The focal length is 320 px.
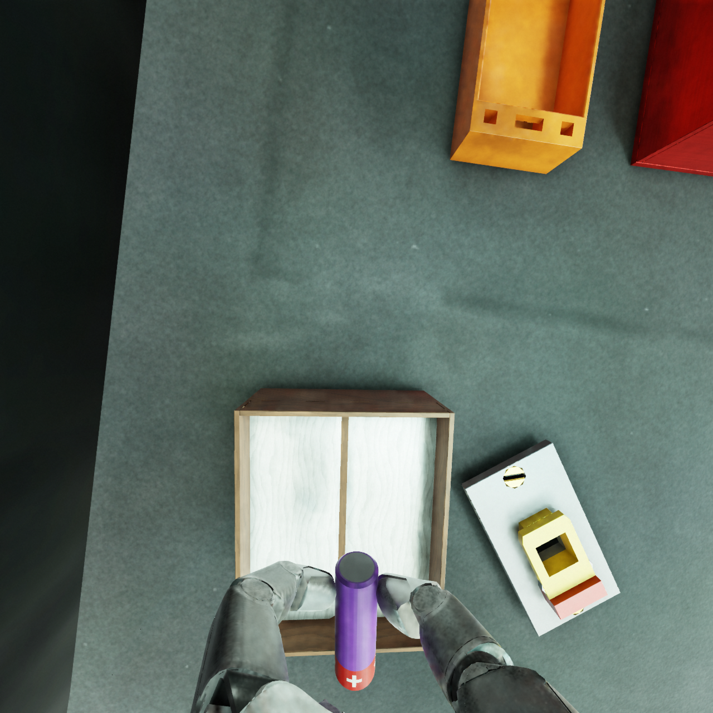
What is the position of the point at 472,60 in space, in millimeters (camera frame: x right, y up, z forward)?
(74, 189, 205)

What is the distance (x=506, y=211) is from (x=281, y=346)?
19.5 centimetres

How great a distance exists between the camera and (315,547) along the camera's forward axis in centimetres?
20.8

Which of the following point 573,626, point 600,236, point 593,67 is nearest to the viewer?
point 593,67

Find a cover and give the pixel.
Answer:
(528,501)

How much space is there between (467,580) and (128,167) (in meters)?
0.404

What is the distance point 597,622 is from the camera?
0.912ft

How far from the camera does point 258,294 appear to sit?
233 mm

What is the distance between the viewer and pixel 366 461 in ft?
0.673

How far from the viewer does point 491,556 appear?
0.870 ft

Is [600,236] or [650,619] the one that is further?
[650,619]

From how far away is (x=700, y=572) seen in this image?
28.0cm

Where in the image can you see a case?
(521, 48)

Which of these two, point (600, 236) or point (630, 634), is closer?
point (600, 236)

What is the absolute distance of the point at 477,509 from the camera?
0.240 m

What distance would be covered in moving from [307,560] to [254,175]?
0.865ft

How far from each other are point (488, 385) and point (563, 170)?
17.0cm

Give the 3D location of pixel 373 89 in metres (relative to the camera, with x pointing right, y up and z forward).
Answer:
(0.012, 0.188, 0.225)

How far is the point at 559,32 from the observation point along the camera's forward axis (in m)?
0.226
